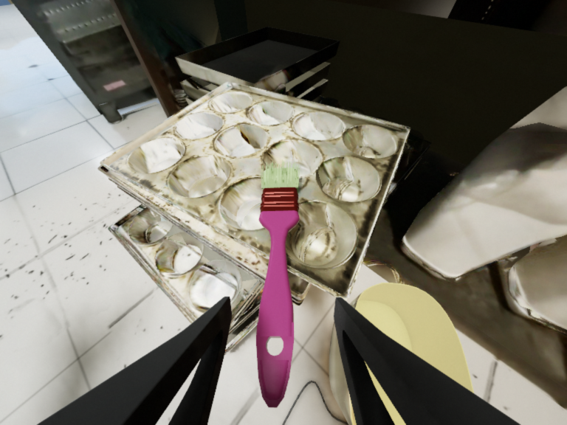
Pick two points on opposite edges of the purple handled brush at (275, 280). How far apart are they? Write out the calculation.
True size ≈ 19.7 cm
Opposite edges: (270, 407), (281, 166)
Size in pixels = √((281 − 270)² + (407 − 166)²) = 241 px
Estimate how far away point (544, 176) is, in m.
0.232
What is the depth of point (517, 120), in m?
0.473
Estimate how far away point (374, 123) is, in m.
0.289
